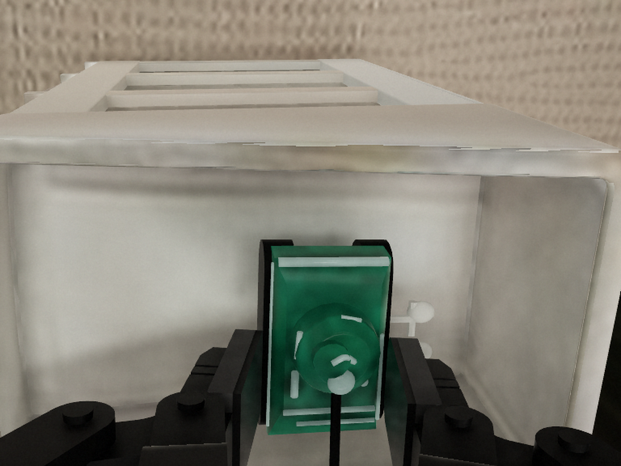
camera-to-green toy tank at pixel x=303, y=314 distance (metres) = 0.147
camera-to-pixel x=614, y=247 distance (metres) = 0.133
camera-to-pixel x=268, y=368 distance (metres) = 0.153
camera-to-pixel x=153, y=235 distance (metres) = 0.175
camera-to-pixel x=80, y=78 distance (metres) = 0.256
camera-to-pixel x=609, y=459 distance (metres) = 0.099
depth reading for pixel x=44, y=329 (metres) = 0.180
